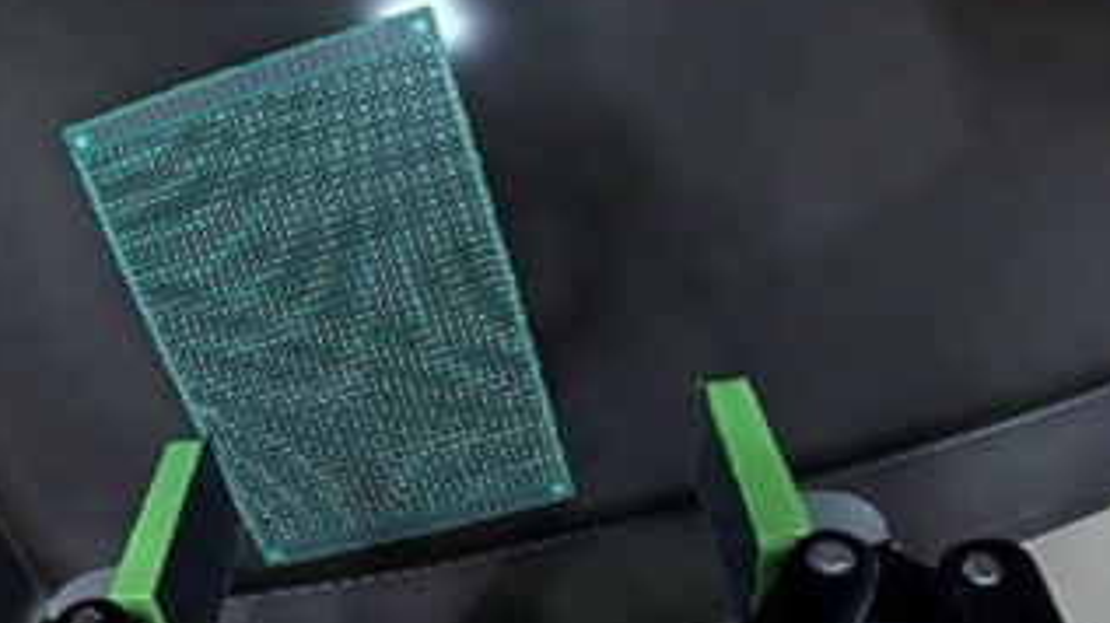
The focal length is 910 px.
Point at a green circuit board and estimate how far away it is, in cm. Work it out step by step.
Position in the image: (323, 253)
Opposite edges: (161, 354), (503, 249)
Span in pixels = sqrt((503 - 161)^2 + (354 - 249)^2) = 358 px
Actual span: about 8.0 cm
Depth = focal length * actual span / span in pixels = 910 * 8.0 / 358 = 20.3 cm
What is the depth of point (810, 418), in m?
0.21
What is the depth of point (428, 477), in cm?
21.3
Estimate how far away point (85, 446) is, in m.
0.21
